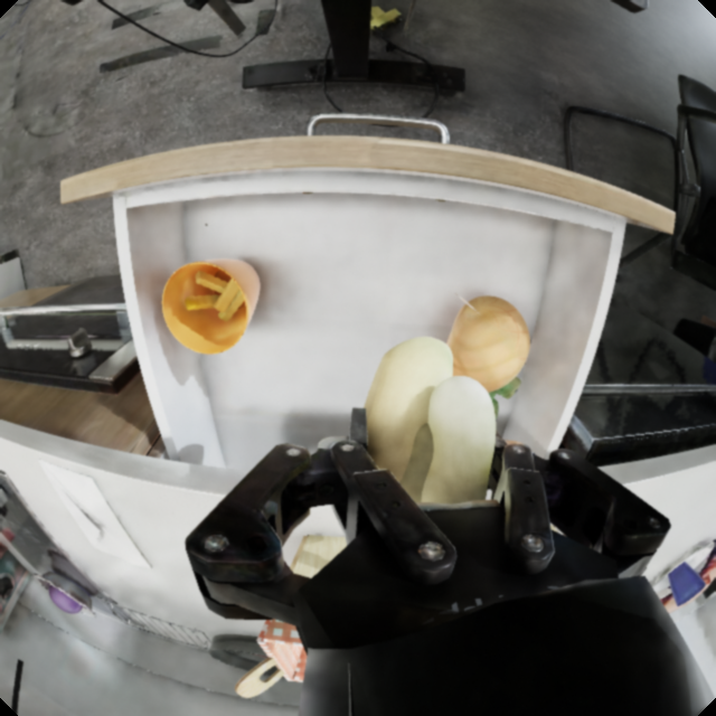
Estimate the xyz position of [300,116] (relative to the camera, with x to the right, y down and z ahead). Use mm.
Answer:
(-166, -693, 800)

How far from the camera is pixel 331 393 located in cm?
37.3

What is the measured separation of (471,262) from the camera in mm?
305

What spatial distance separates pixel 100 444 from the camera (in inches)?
10.97

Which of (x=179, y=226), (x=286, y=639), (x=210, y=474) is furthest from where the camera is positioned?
(x=179, y=226)

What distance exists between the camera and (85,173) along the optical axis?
0.504ft

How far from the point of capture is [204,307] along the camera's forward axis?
0.283 meters

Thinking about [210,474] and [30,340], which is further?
[30,340]

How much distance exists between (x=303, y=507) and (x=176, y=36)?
133.3 centimetres

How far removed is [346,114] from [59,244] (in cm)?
141.1

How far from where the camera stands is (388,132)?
2.699 ft

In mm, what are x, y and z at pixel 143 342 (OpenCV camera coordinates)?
(-177, -13, 243)

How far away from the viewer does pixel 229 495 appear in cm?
8.5

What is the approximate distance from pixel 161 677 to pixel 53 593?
0.993 feet

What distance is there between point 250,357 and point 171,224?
16.1cm

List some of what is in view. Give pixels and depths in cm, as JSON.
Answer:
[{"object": "black chair", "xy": [681, 265], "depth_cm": 51.8}, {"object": "folded white paper", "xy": [74, 498], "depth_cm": 24.8}]

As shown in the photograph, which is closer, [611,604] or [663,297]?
[611,604]

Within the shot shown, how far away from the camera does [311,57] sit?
0.709 metres
